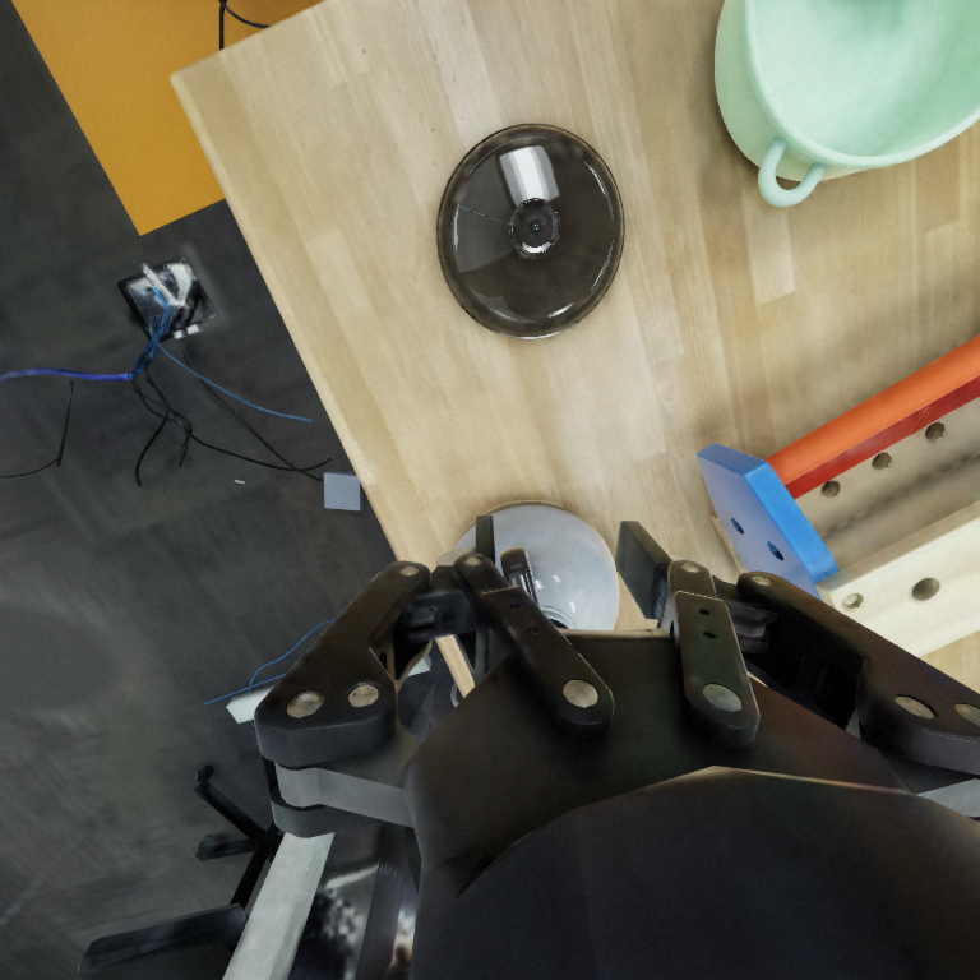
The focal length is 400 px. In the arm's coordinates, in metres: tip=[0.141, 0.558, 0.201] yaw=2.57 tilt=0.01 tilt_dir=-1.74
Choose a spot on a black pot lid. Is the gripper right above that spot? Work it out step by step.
Black pot lid: at (553, 189)
Spot straight below the gripper: (523, 454)
Offset right in the image ≈ 0.008 m
Offset up in the image ≈ 0.171 m
Image right, in the arm's axes = (cos(yaw), sin(yaw)) = (cos(2.57), sin(2.57)) = (-0.841, 0.541)
Image up, in the arm's axes = (-sin(yaw), cos(yaw)) = (-0.541, -0.841)
Move = offset right × image right + offset up × image up = 0.008 × (-0.841, 0.541) + 0.171 × (-0.541, -0.841) = (-0.099, -0.139) m
Goal = tip + move = (0.141, 0.558) + (-0.099, -0.139) = (0.042, 0.419) m
Length of the move = √((-0.099)² + (-0.139)²) = 0.171 m
Lined up (within 0.02 m)? 0.171 ≥ 0.02, so no
